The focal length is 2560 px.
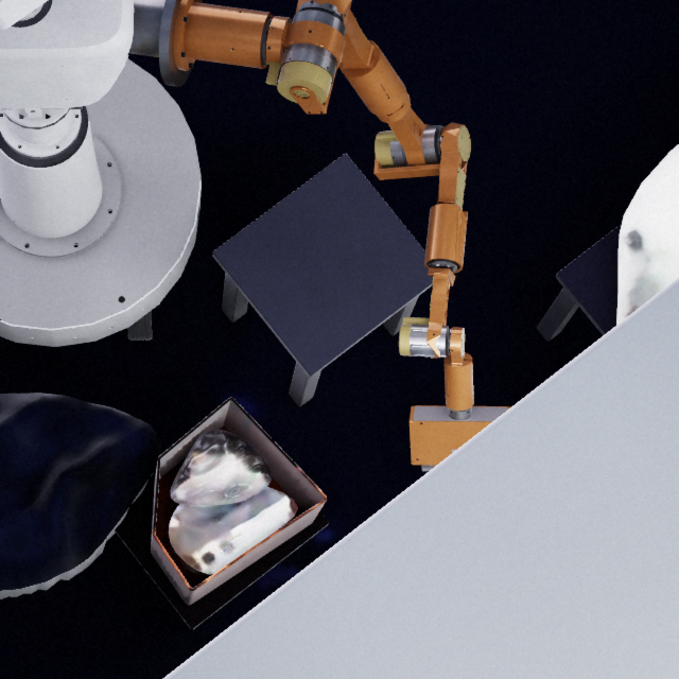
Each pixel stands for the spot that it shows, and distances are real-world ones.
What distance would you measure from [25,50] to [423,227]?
5.012ft

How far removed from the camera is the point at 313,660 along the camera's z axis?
9.508 ft

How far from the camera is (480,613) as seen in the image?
292.2 centimetres

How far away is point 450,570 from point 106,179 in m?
1.847

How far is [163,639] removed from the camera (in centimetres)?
478.3

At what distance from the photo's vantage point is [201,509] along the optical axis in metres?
4.380

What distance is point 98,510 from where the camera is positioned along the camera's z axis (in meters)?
4.411

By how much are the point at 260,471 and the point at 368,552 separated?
56.98 inches

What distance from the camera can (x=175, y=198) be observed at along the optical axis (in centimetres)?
461.7

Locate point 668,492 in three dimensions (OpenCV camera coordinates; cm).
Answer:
(38.1, 17.8, 296.6)

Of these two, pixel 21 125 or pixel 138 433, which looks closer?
pixel 21 125

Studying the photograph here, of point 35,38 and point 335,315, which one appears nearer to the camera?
point 35,38

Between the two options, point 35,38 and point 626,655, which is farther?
point 35,38

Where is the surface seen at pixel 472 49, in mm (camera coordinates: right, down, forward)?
(263, -574, 5067)

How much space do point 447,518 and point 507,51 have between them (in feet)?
7.464

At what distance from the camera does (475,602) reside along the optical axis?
9.594 ft

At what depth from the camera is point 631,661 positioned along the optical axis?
292.2 centimetres

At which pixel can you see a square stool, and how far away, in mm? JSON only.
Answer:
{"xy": [302, 255], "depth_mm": 4502}
